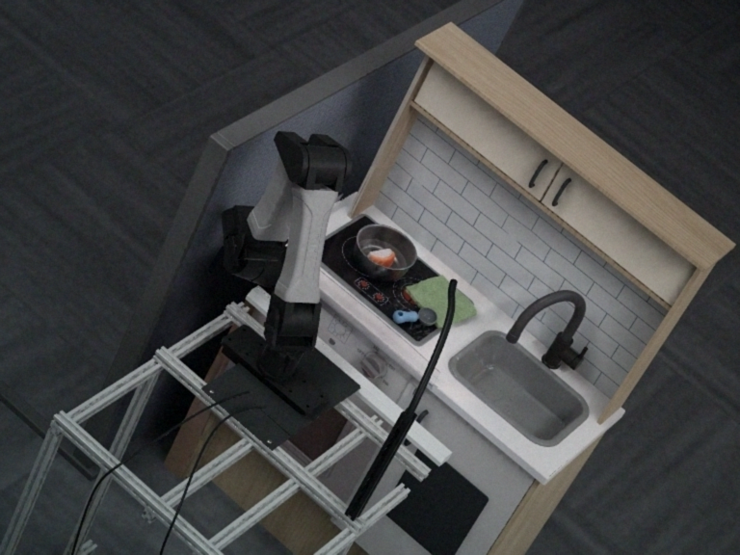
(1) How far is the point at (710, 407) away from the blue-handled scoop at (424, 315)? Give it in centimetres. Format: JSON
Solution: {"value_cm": 139}
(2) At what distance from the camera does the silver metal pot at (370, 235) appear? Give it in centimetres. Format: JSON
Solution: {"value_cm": 409}
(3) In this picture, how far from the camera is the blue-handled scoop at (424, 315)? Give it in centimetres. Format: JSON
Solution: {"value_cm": 401}
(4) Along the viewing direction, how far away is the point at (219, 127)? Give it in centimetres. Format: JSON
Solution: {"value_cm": 525}
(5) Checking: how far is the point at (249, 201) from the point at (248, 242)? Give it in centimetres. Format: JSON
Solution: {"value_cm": 26}
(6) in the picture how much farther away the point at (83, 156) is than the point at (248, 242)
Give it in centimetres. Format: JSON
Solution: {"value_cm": 121}
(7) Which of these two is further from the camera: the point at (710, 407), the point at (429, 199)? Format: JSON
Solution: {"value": "point at (710, 407)"}
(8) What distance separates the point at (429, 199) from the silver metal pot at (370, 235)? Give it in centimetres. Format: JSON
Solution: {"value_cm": 13}
